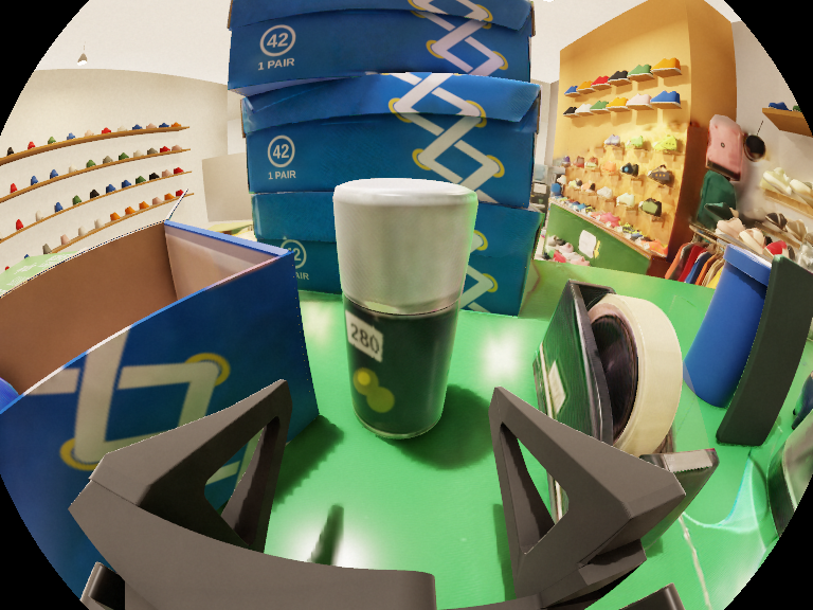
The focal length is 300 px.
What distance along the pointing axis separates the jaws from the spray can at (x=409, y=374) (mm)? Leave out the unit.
37

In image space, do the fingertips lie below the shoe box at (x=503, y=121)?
yes

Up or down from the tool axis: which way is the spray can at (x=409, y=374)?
down

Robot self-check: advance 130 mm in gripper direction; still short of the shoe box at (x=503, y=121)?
yes

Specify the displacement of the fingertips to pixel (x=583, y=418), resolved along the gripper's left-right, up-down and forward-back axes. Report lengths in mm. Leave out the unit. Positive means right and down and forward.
[+97, +28, +5]

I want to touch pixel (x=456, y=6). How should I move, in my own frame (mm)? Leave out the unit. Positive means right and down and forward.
[+59, -266, +212]

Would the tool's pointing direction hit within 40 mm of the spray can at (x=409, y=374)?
yes

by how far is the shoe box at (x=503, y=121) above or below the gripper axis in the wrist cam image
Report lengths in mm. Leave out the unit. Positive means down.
-134

